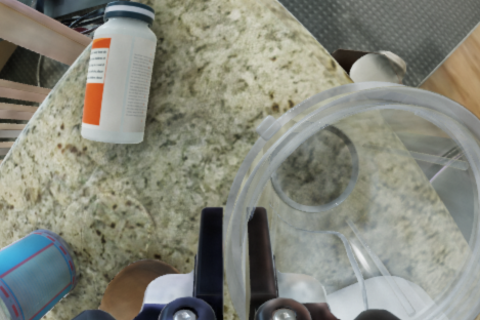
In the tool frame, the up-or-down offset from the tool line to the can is 97 millimetres down.
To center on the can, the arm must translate left.
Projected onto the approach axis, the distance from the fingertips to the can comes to 42 millimetres.
